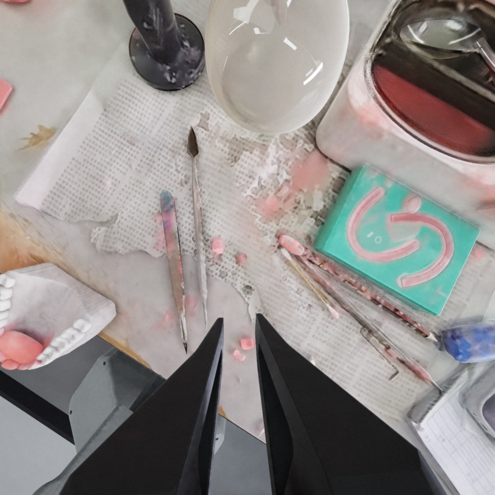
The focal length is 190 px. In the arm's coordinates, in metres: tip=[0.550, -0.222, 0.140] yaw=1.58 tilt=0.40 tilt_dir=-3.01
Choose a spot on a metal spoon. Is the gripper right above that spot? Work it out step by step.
Metal spoon: at (458, 41)
Where the gripper would land: (241, 298)
Error right in the image: about 0.134 m
Error up in the image: about 0.172 m
Image right, in the arm's axes = (cos(yaw), sin(yaw)) = (cos(1.58), sin(1.58)) = (-0.009, 1.000)
Image up, in the arm's axes = (-sin(yaw), cos(yaw)) = (-1.000, -0.009)
Move = error right * image right + error up * image up = 0.134 * (-0.009, 1.000) + 0.172 * (-1.000, -0.009) = (-0.173, 0.132) m
Goal = tip + move = (0.550, -0.222) + (-0.173, 0.132) = (0.377, -0.090) m
Length of the move = sqrt((-0.173)^2 + 0.132^2) = 0.218 m
Lined up (within 0.02 m)? 0.218 >= 0.02, so no
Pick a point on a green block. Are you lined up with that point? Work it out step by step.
Green block: at (369, 228)
Where the gripper would land: (241, 298)
Error right in the image: about 0.098 m
Error up in the image: about 0.059 m
Image right, in the arm's axes = (cos(yaw), sin(yaw)) = (cos(1.58), sin(1.58)) = (-0.009, 1.000)
Image up, in the arm's axes = (-sin(yaw), cos(yaw)) = (-1.000, -0.009)
Move = error right * image right + error up * image up = 0.098 * (-0.009, 1.000) + 0.059 * (-1.000, -0.009) = (-0.060, 0.097) m
Goal = tip + move = (0.550, -0.222) + (-0.060, 0.097) = (0.490, -0.125) m
Length of the move = sqrt((-0.060)^2 + 0.097^2) = 0.114 m
Lined up (within 0.02 m)? 0.114 >= 0.02, so no
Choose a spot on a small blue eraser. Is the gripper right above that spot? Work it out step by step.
Small blue eraser: at (465, 338)
Where the gripper would land: (241, 298)
Error right in the image: about 0.177 m
Error up in the image: about -0.026 m
Image right, in the arm's axes = (cos(yaw), sin(yaw)) = (cos(1.58), sin(1.58)) = (-0.009, 1.000)
Image up, in the arm's axes = (-sin(yaw), cos(yaw)) = (-1.000, -0.009)
Move = error right * image right + error up * image up = 0.177 * (-0.009, 1.000) + (-0.026) * (-1.000, -0.009) = (0.024, 0.177) m
Goal = tip + move = (0.550, -0.222) + (0.024, 0.177) = (0.574, -0.045) m
Length of the move = sqrt(0.024^2 + 0.177^2) = 0.179 m
Lined up (within 0.02 m)? 0.179 >= 0.02, so no
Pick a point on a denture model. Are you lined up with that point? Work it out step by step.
Denture model: at (53, 306)
Where the gripper would land: (241, 298)
Error right in the image: about -0.145 m
Error up in the image: about -0.005 m
Image right, in the arm's axes = (cos(yaw), sin(yaw)) = (cos(1.58), sin(1.58)) = (-0.009, 1.000)
Image up, in the arm's axes = (-sin(yaw), cos(yaw)) = (-1.000, -0.009)
Move = error right * image right + error up * image up = -0.145 * (-0.009, 1.000) + (-0.005) * (-1.000, -0.009) = (0.006, -0.145) m
Goal = tip + move = (0.550, -0.222) + (0.006, -0.145) = (0.556, -0.367) m
Length of the move = sqrt(0.006^2 + (-0.145)^2) = 0.145 m
Lined up (within 0.02 m)? 0.145 >= 0.02, so no
